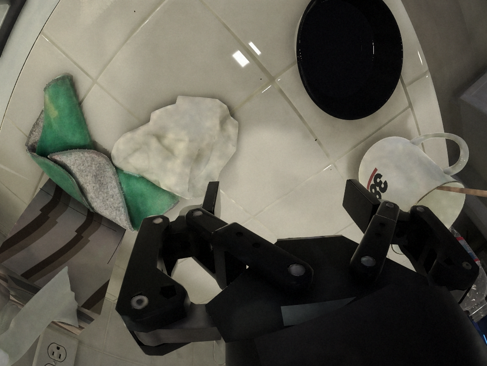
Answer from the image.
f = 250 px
Tool tip moves 4 inches along its heading. Still short of the crumpled white cloth near (177, 157) afterwards?
No.

Tool tip moves 0.7 inches along its heading. Still short of the black pan near (345, 60) afterwards?
Yes.

Tool tip moves 1.6 inches along its heading. Still short of the green grey cloth near (59, 154) afterwards?
No.

Tool tip moves 0.54 inches along its heading. Still short of the point at (45, 190) afterwards?
Yes.

Tool tip moves 1 inch along its heading. Still short of the point at (228, 49) afterwards?
Yes.

Tool tip moves 3.6 inches along its heading. Still short of the point at (413, 85) afterwards?
No.

Does pointing the jaws straight at the green grey cloth near (59, 154) require an upward or a downward shift in the gripper camera image?
Up.

